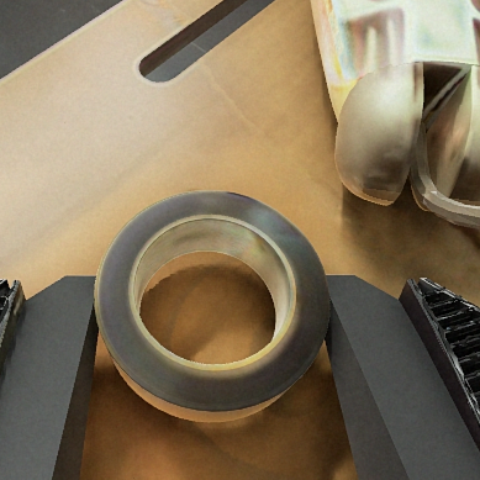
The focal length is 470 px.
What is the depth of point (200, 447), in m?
0.122
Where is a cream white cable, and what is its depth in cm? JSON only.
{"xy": [475, 214], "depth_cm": 11.1}
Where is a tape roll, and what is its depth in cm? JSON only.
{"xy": [179, 397], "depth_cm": 10.0}
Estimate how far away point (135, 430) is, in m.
0.124
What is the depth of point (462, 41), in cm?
13.0
